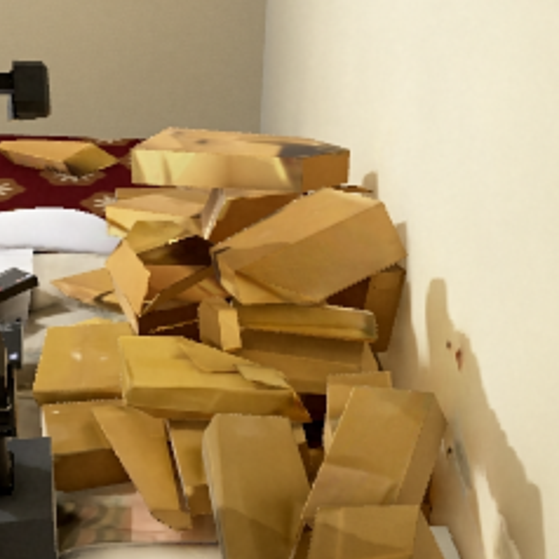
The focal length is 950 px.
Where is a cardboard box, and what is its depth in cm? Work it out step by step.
Position in the image: (226, 334)
Endpoints: (199, 327), (373, 313)
Apparent size = sqrt((373 - 199)^2 + (327 - 313)^2) = 175 px
Real size: about 22.9 cm
Depth = focal length * real size / apparent size = 950 * 22.9 / 175 = 124.3 cm
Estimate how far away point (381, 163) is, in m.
1.46
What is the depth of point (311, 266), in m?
1.23
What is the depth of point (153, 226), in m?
1.35
